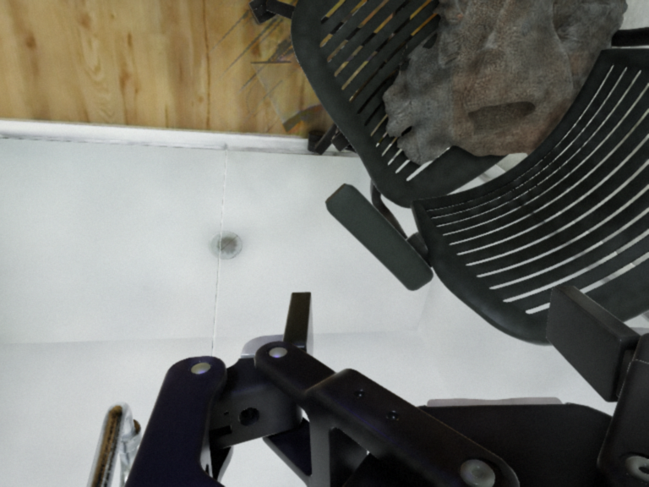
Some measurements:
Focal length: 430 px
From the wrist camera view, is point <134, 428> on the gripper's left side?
Yes
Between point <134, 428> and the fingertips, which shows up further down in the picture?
Point <134, 428>
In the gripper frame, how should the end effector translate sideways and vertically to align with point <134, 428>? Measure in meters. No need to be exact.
Left: 0.24 m, then down: 0.25 m
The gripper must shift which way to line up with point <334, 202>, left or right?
Left
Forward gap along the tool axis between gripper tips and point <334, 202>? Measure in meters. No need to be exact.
~0.44 m
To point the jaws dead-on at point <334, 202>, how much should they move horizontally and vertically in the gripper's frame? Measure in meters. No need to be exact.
Left: 0.03 m, then down: 0.06 m
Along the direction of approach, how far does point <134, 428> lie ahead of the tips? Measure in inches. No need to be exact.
~8 in
